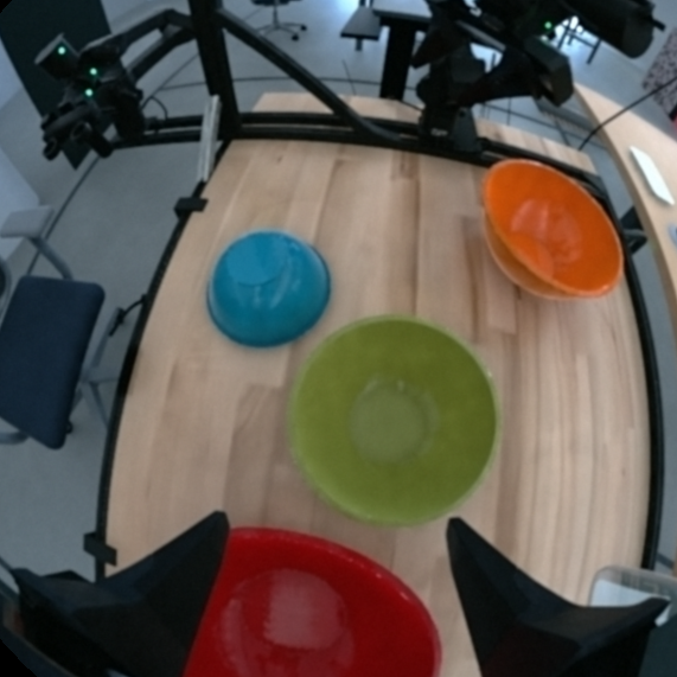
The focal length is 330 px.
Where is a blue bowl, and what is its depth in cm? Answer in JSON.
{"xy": [275, 281], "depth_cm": 32.3}
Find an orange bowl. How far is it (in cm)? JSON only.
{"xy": [518, 205], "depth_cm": 43.6}
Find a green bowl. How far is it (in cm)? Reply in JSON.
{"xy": [371, 423], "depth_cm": 33.3}
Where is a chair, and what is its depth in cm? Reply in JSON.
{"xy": [49, 363], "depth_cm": 61.4}
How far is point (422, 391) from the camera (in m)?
0.34
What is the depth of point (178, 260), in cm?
39.6
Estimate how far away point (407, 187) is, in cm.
46.9
